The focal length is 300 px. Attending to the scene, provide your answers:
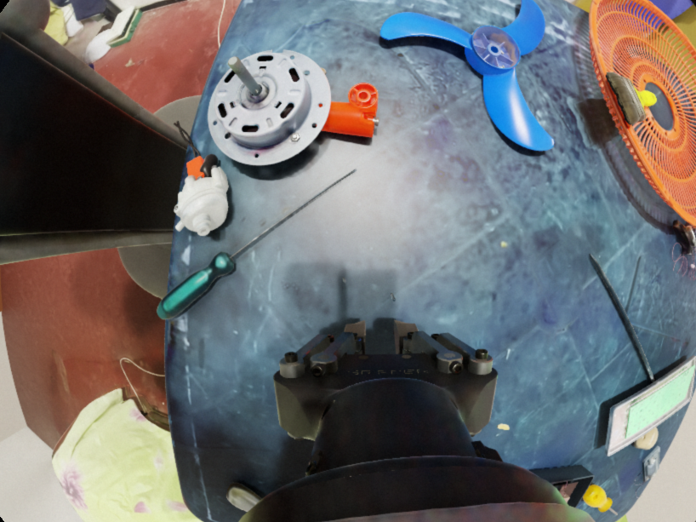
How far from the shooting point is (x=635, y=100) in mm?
161

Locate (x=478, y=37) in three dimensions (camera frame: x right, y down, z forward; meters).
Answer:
(0.125, -0.220, 0.220)

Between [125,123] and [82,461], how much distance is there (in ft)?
3.363

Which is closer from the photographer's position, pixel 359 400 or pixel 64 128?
pixel 359 400

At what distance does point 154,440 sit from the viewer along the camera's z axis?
2.494 feet

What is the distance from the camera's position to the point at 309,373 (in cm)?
11.7

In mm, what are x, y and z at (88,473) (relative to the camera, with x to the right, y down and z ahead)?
(-814, 650, 518)

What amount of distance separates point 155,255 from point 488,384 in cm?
76.6

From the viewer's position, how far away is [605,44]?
0.194 meters

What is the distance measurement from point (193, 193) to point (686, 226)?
550mm

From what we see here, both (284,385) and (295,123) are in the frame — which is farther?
(295,123)

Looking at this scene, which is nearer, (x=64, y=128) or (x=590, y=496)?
(x=64, y=128)

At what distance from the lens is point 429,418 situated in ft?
0.211

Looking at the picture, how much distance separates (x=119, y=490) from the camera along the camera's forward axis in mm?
524

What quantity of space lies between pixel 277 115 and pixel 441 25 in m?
0.183

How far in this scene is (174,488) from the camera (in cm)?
59.9

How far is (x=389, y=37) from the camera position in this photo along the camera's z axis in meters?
0.213
